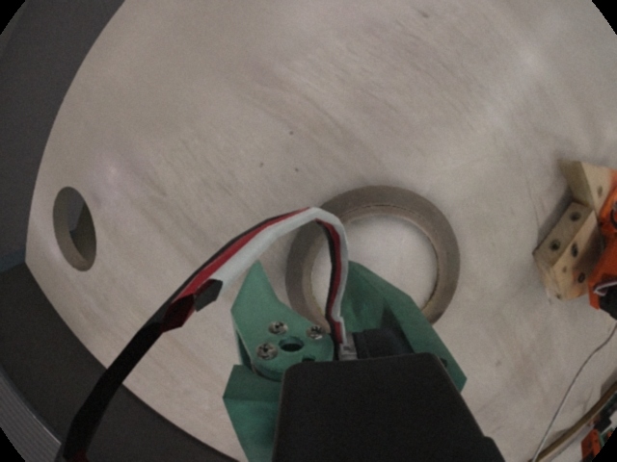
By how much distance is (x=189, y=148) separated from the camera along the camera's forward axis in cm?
12.7

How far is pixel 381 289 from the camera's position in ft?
0.28

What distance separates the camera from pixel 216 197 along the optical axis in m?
0.13

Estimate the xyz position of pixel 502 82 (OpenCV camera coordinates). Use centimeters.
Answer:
(11.9, -9.1, 10.2)

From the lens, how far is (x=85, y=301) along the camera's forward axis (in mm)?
166

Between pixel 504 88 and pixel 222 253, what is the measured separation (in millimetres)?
176

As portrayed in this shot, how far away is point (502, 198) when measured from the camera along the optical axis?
0.395 feet

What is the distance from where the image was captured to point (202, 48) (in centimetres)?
11.1

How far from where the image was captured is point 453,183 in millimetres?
121

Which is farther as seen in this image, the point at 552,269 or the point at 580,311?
the point at 580,311

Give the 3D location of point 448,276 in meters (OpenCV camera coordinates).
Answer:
(0.083, 0.027, 0.131)

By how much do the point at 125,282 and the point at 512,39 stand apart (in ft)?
1.07

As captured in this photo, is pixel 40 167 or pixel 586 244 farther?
pixel 40 167

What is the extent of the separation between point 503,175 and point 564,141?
7.4 cm

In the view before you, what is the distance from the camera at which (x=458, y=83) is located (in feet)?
0.35

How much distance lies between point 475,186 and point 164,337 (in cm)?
23.9
